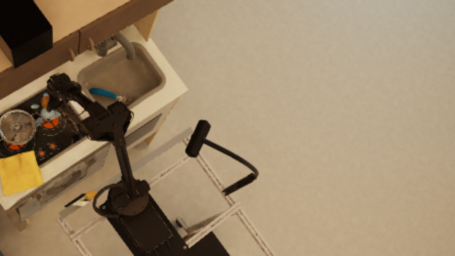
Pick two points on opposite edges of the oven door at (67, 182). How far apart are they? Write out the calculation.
True span ≈ 34.0 cm
Endpoints: (18, 215), (105, 157)
Span in pixels = sqrt((105 - 18)^2 + (215 - 157)^2) = 105 px
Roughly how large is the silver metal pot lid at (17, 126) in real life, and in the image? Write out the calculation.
True span ≈ 8.2 cm
Endpoints: (17, 113), (17, 141)
Span in pixels = 141 - 113 = 28 px
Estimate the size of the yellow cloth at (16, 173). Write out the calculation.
True span ≈ 10.4 cm
Endpoints: (1, 178), (38, 167)
Span in pixels = sqrt((38 - 1)^2 + (178 - 167)^2) = 39 px
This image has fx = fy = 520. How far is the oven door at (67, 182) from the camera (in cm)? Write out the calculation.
Distance = focal length * true span / span in pixels = 520 * 34.0 / 105 = 168.4 cm
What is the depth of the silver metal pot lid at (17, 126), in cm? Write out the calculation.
Distance = focal length * true span / span in pixels = 520 * 8.2 / 28 = 152.3 cm
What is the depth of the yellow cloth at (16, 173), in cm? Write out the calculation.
Distance = focal length * true span / span in pixels = 520 * 10.4 / 39 = 138.7 cm
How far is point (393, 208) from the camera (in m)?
2.537
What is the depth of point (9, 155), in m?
1.456
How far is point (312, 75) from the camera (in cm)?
257.0
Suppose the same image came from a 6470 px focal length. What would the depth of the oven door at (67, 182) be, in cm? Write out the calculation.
Distance = focal length * true span / span in pixels = 6470 * 34.0 / 105 = 2095.0 cm
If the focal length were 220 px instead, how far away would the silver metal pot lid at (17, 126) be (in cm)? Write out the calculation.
Distance = focal length * true span / span in pixels = 220 * 8.2 / 28 = 64.4 cm
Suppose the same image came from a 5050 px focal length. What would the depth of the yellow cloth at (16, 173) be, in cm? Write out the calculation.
Distance = focal length * true span / span in pixels = 5050 * 10.4 / 39 = 1346.7 cm
